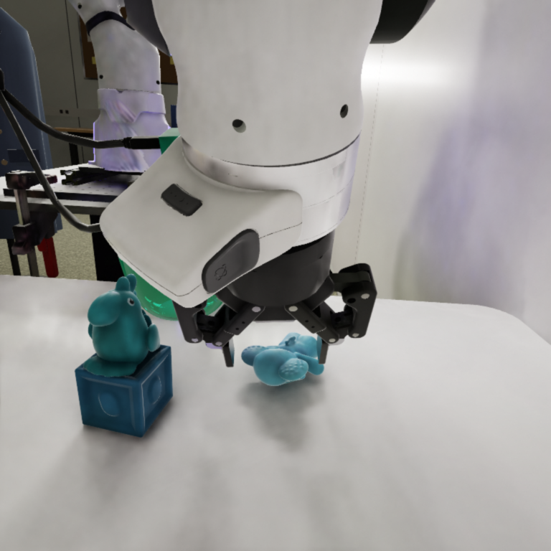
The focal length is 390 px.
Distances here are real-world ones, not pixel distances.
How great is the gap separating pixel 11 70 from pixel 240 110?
2060mm

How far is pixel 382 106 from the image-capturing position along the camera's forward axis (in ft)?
4.801

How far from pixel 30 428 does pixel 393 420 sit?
0.994 ft

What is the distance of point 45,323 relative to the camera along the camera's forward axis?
1.527ft

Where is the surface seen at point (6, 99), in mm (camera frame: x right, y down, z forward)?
(-192, -126, 277)

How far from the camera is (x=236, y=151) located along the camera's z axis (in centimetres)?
15.3

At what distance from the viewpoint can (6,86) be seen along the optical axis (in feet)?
5.471

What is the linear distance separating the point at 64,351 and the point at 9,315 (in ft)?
0.415

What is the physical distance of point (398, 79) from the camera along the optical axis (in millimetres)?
1271

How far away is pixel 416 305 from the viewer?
22.89 inches

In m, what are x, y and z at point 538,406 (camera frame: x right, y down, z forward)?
(0.254, 0.126, 0.374)

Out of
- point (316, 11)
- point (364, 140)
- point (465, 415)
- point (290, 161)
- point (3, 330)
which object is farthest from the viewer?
point (364, 140)

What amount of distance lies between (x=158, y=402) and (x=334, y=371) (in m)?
0.180

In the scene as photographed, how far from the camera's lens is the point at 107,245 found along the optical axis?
0.709 meters

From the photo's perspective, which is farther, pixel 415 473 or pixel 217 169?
pixel 415 473

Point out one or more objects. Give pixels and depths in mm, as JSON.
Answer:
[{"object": "light blue toy", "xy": [269, 366], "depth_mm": 356}, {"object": "teal toy", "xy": [129, 340], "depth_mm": 293}, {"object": "blue block", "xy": [139, 399], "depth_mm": 294}]

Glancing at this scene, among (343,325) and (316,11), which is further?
(343,325)

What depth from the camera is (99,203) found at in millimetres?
635
